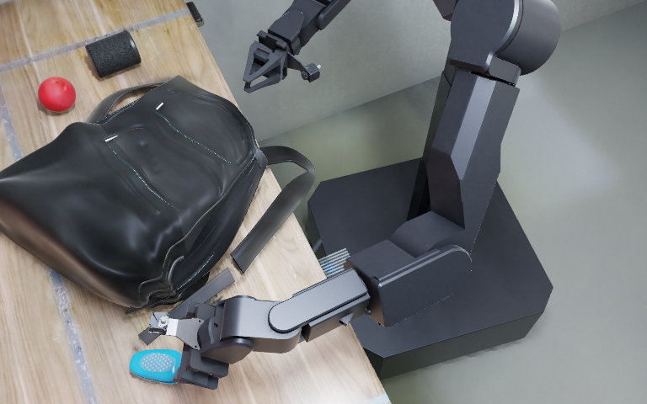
Looking through the camera, the surface at [460, 75] is about 96 cm away.
The actual distance between the surface at [173, 278] and the red ball at pixel [56, 93] is close to 52 cm.
Comparing how far the black backpack at pixel [131, 239] and the black cylinder at pixel [106, 57] are from the camera, the farther is the black cylinder.
Out of the surface at [541, 181] and the red ball at pixel [56, 93], the one further from the camera is the surface at [541, 181].
For the surface at [357, 363] versus the surface at [455, 311], closer to the camera is the surface at [357, 363].
From the lens, the surface at [583, 126] is about 254 cm away.
From the viewpoint of this photo, the surface at [189, 282] is 117 cm away.
